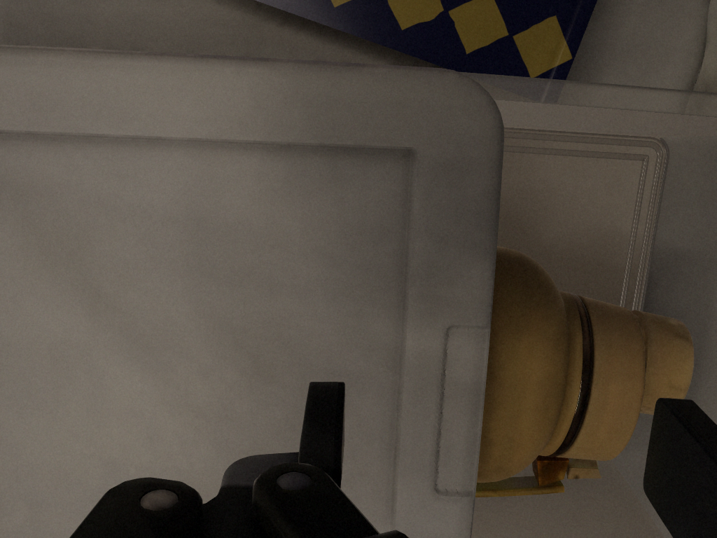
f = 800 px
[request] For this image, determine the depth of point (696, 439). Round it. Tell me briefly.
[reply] Approximately 14 cm.
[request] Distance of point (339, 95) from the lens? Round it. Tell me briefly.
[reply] Estimated at 22 cm.
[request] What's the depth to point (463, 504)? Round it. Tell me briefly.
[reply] Looks like 25 cm.
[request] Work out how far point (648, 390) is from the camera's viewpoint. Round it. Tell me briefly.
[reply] 31 cm.
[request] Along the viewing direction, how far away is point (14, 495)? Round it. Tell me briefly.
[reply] 26 cm.
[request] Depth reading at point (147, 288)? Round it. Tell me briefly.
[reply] 24 cm or so.
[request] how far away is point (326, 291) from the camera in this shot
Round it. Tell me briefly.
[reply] It's 24 cm away.
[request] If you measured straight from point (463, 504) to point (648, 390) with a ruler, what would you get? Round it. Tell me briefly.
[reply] Approximately 10 cm.
